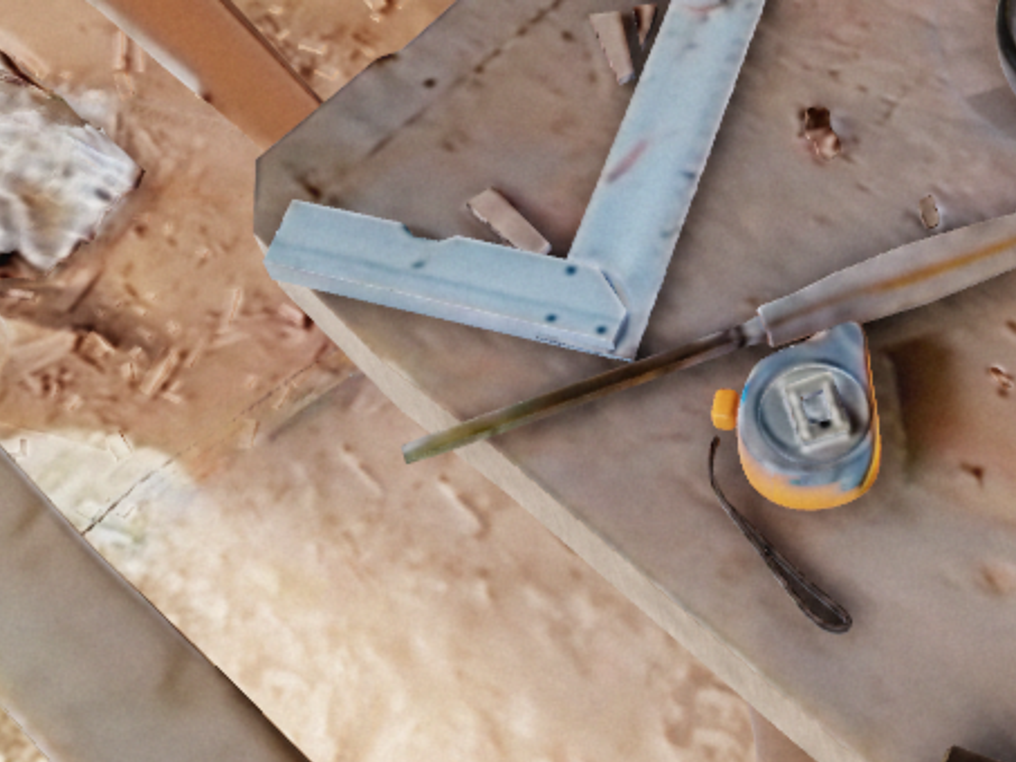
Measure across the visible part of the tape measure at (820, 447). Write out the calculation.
Actual size ≈ 6.1 cm
Edges: (777, 352), (845, 501)
Apparent size = √((845 - 777)² + (501 - 352)²) = 164 px
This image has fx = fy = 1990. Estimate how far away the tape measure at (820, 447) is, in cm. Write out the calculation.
Distance from the camera = focal length × actual size / apparent size = 1990 × 6.1 / 164 = 74.0 cm
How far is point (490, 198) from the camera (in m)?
0.811
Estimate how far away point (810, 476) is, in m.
0.714
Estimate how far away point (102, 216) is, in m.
1.699
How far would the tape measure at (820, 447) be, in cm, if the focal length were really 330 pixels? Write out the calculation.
Distance from the camera = focal length × actual size / apparent size = 330 × 6.1 / 164 = 12.3 cm
